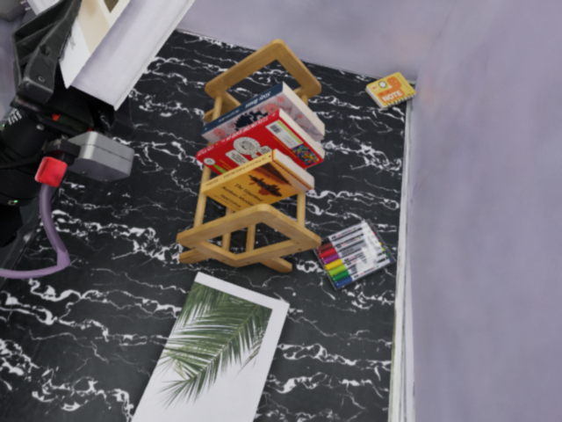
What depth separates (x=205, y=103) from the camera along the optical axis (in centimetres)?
93.1

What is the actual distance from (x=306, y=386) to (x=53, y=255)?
519 mm

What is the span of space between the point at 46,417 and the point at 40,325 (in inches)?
5.71

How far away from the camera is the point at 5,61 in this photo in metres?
0.923

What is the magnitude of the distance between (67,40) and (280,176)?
1.224ft

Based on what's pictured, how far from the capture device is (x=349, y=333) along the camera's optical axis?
71.7 cm

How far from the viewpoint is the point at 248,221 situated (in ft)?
1.863

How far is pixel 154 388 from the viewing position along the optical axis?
0.606 meters

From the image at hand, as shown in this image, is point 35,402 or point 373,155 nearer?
point 35,402

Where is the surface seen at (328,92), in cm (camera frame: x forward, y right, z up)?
(99.3, 12.2, 30.1)

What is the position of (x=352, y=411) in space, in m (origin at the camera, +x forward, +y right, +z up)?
(0.657, 0.121, -0.337)

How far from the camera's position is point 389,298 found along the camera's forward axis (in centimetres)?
75.6

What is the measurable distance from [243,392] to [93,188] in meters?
0.497

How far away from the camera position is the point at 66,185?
791mm

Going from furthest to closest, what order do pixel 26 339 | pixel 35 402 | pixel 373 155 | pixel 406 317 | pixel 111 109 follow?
pixel 373 155
pixel 406 317
pixel 26 339
pixel 35 402
pixel 111 109

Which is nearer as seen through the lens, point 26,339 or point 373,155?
point 26,339

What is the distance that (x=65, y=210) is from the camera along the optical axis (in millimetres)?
766

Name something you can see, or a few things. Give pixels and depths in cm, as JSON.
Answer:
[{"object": "yellow-orange book", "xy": [239, 188], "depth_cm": 69.0}, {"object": "small orange notebook", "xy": [384, 93], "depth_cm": 99.9}, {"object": "wooden shelf rack", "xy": [191, 236], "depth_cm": 62.6}, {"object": "white palm leaf book", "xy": [221, 383], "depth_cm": 61.8}]
